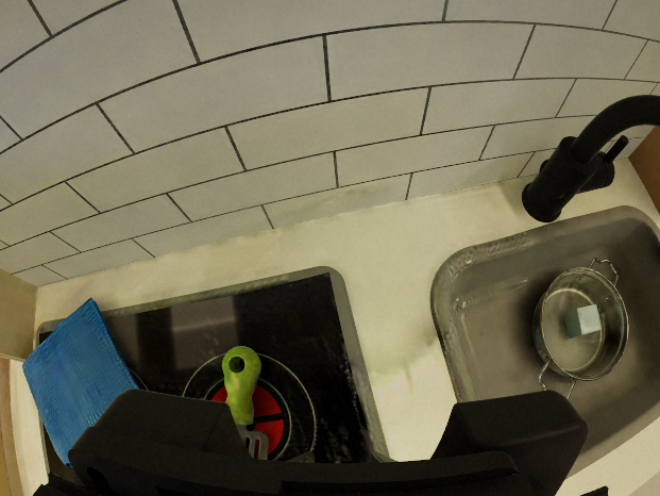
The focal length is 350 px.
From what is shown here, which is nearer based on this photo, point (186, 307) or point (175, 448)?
point (175, 448)

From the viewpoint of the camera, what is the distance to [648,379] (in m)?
0.210

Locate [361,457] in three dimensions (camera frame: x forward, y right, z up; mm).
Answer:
(181, 17, -125)

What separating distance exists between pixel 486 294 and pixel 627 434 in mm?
171

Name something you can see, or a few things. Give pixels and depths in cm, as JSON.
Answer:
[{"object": "black tap", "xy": [609, 162], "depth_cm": 19.1}, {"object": "green handled spatula", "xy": [244, 381], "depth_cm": 18.5}, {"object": "silver metal pot", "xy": [561, 294], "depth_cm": 27.2}]

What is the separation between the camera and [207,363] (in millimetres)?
210

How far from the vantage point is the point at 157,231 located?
0.710 ft

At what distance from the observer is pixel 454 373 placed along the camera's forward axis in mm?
195

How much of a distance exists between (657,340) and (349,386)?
300 millimetres

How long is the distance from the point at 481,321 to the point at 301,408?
169 mm

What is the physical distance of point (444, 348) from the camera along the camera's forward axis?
203 millimetres

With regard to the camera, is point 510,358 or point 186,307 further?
point 510,358

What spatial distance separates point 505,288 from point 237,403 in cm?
23.4

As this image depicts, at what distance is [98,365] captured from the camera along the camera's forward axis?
0.669ft

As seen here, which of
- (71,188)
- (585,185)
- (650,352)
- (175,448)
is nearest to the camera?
(175,448)

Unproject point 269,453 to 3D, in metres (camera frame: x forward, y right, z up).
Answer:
(0.185, -0.039, -0.126)

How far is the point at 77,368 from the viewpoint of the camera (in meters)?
0.204

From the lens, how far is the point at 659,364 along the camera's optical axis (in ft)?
0.685
